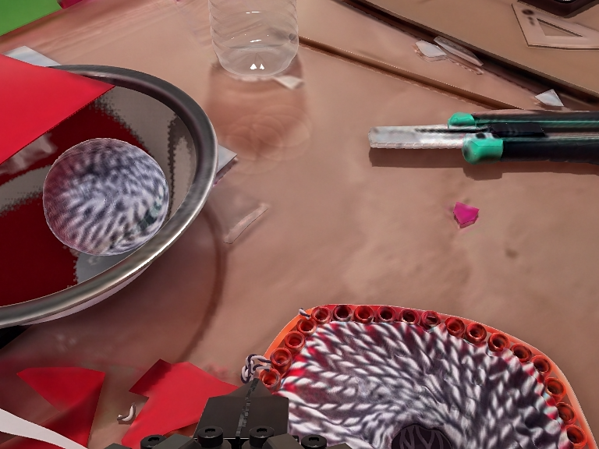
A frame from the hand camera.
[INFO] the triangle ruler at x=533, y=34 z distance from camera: 39.6 centimeters.
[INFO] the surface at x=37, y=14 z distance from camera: 44.1 centimeters.
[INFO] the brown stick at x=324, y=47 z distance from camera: 40.4 centimeters.
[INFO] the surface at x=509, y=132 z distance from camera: 31.0 centimeters.
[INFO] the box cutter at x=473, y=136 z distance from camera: 30.8 centimeters.
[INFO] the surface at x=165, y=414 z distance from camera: 21.3 centimeters.
